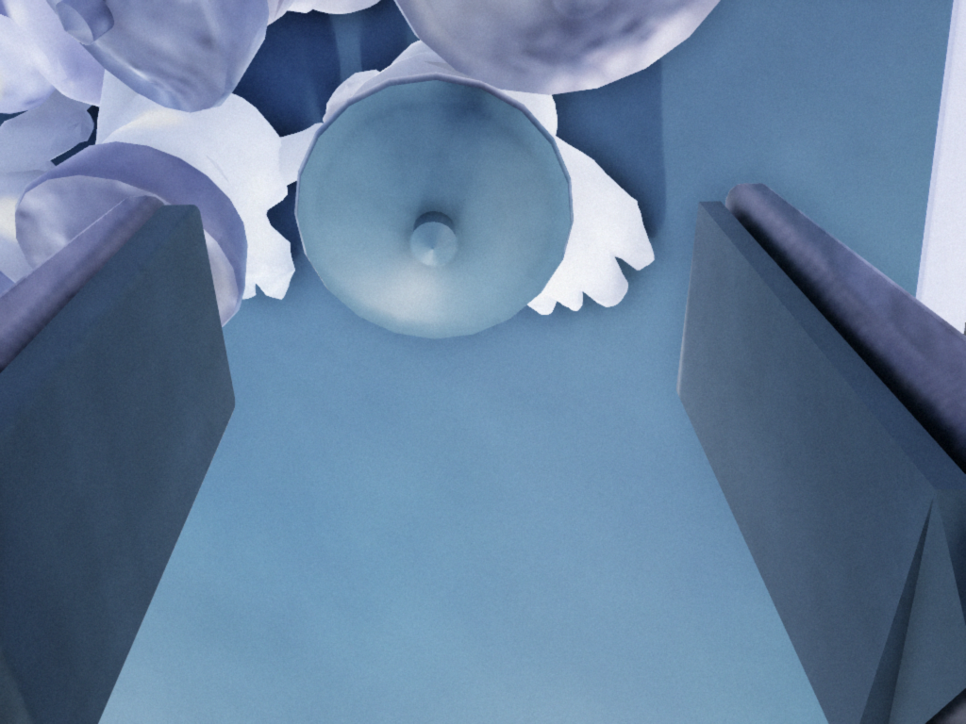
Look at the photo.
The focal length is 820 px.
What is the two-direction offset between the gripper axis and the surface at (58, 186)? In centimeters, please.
left by 4.6 / up by 0.5

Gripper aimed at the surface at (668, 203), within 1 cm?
no

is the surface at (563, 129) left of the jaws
no

